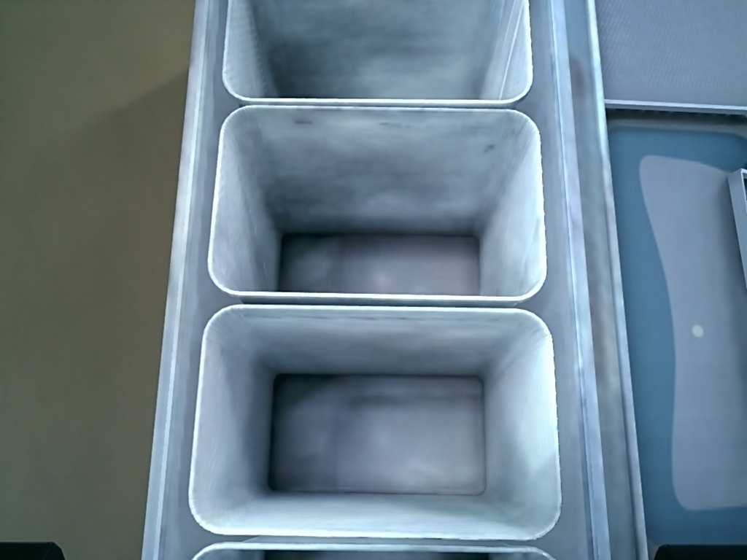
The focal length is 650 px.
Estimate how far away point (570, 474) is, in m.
0.162
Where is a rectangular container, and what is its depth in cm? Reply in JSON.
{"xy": [484, 420], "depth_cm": 24.7}
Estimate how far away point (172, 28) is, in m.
0.307
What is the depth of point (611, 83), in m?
0.205
